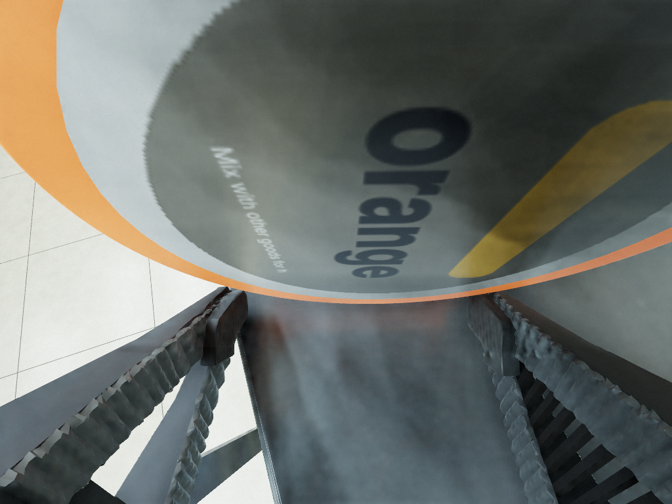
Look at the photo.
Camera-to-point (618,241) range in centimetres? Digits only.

5.5

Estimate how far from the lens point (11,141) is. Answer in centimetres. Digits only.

3.2

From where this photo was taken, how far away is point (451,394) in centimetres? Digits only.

10.1

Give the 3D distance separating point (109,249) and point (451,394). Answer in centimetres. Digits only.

189.7

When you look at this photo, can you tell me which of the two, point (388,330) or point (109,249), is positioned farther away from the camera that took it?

point (109,249)

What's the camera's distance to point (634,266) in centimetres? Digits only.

11.8

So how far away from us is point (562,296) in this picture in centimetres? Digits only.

11.4

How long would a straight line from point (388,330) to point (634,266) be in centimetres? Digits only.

10.2

